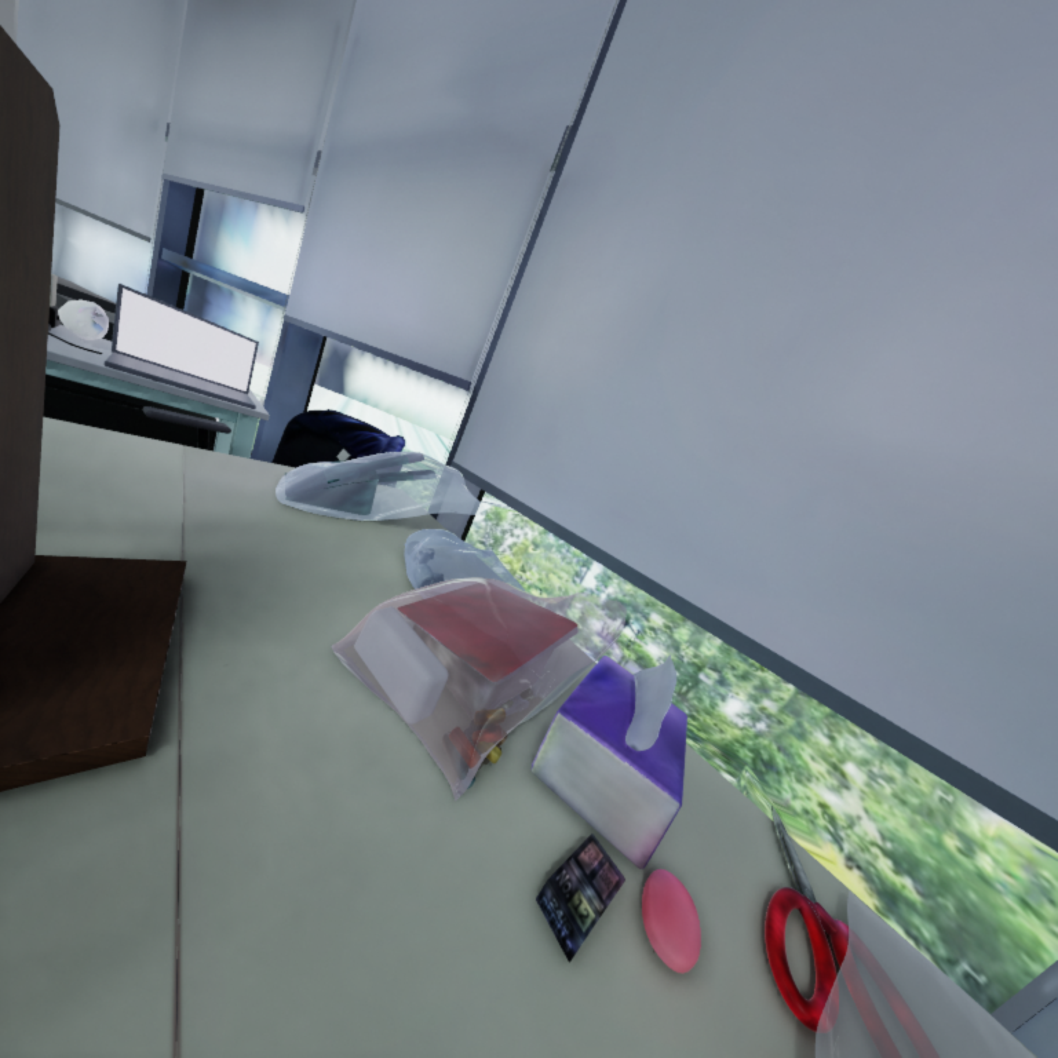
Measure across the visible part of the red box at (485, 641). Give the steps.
Actual span ≈ 15.2 cm
Edges: (434, 584), (545, 707)
Apparent span = √((545 − 434)² + (707 − 584)²) = 166 px
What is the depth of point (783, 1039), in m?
0.176
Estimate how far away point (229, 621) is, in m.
0.271
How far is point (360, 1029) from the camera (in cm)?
12.8
